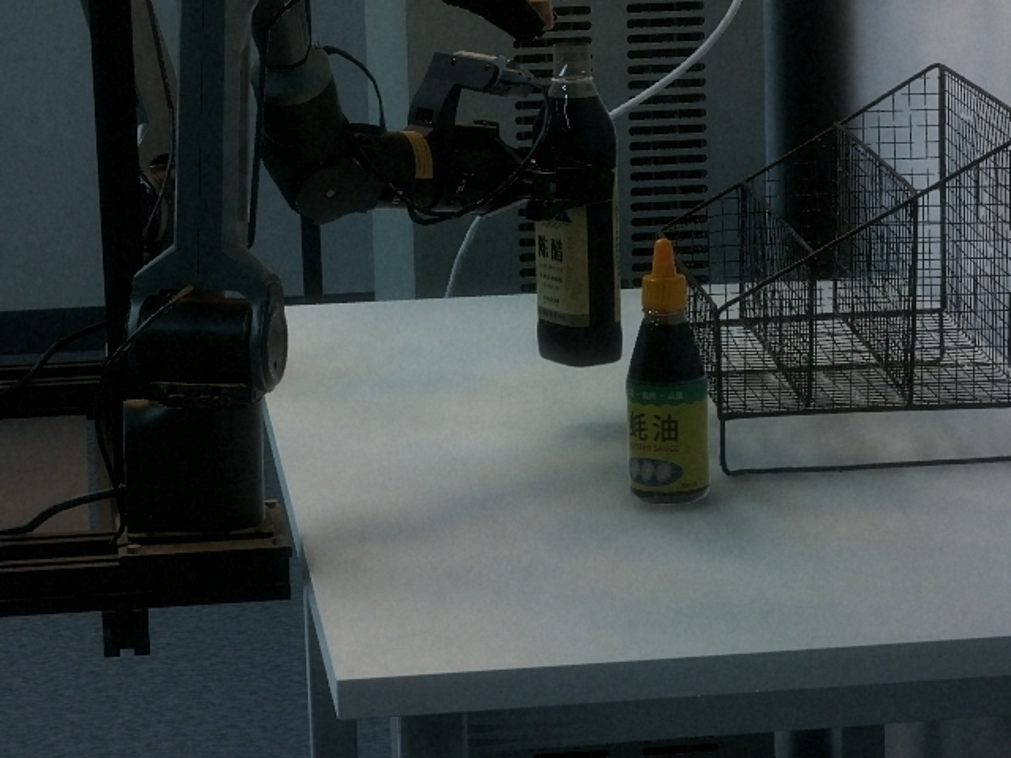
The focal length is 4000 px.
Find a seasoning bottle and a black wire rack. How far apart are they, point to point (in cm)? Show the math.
Seasoning bottle: at (661, 406), depth ≈ 272.1 cm
Black wire rack: at (830, 409), depth ≈ 281.4 cm
Offset in the image plane ≈ 12.2 cm
Depth offset = 281.4 - 272.1 = 9.3 cm
Total distance = √(offset in the image plane² + depth offset²) = √(12.2² + 9.3²) = 15.3 cm
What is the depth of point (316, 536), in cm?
269.0
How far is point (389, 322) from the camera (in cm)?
342.8
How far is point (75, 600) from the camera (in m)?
2.585
